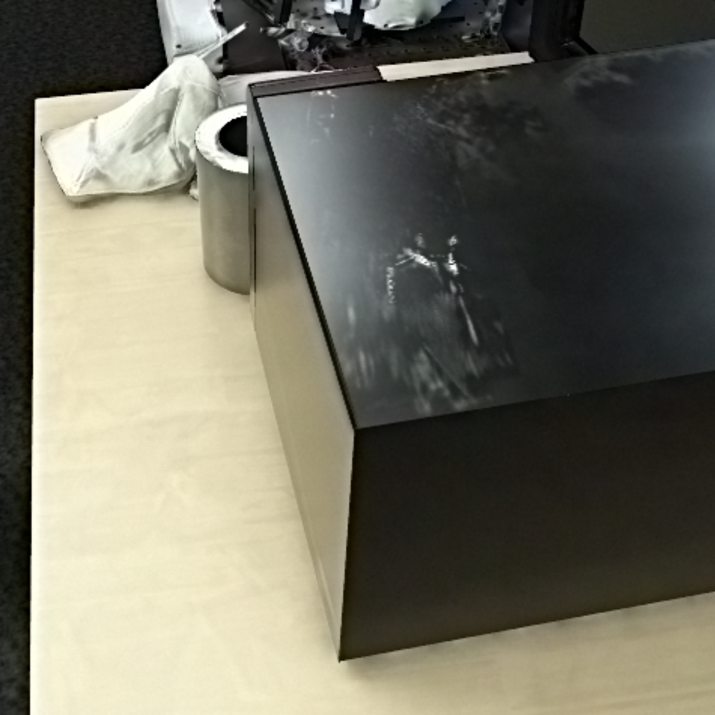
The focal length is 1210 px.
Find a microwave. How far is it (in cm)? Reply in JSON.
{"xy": [637, 411], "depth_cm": 70.5}
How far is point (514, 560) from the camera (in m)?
0.79
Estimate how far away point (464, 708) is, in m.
0.83
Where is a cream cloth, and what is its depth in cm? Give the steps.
Location: (160, 134)
Endpoints: (60, 189), (226, 97)
Size in pixels = √((226 - 60)² + (189 - 97)²) = 190 px
Real size ≈ 20.7 cm
Depth = focal length × real size / size in pixels = 1210 × 20.7 / 190 = 131.8 cm
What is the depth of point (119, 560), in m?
0.93
